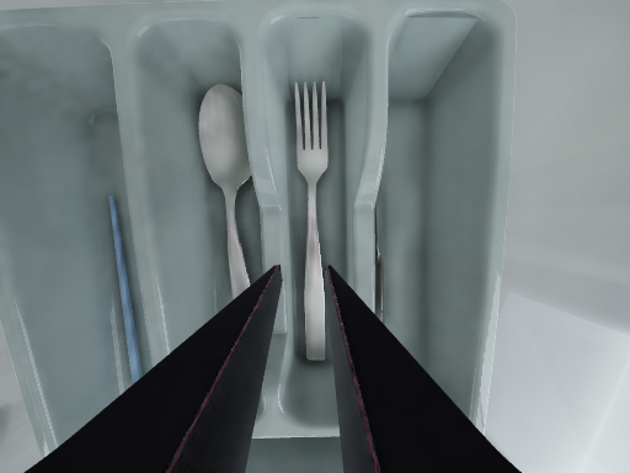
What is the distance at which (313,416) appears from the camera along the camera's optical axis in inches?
5.01

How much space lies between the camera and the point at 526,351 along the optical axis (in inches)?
6.81

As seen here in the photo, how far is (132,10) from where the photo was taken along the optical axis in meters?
0.10

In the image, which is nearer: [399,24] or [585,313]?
[399,24]

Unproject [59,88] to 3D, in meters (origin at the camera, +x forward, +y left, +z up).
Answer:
(0.126, 0.164, 0.095)

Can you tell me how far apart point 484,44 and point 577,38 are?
13.4cm

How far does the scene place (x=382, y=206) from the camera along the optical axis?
0.16 metres

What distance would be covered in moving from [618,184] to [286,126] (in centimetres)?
27.5

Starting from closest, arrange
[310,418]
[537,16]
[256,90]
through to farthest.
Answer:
1. [256,90]
2. [310,418]
3. [537,16]

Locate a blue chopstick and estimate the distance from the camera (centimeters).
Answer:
(134,354), 16.2 centimeters

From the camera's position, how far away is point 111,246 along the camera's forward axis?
6.21 inches

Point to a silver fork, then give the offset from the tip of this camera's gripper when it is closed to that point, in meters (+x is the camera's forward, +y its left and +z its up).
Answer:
[318, 164], offset (0.056, -0.007, 0.072)

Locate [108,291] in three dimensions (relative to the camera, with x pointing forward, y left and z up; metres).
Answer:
(0.158, 0.165, -0.044)

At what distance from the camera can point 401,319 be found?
0.17 metres

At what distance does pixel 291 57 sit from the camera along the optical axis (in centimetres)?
11.8

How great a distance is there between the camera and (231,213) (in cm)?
13.9

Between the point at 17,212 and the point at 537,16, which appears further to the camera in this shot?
the point at 537,16

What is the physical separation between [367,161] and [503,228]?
8.1 cm

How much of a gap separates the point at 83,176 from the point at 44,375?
131 mm

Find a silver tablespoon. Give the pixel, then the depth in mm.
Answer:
(228,143), 151 mm
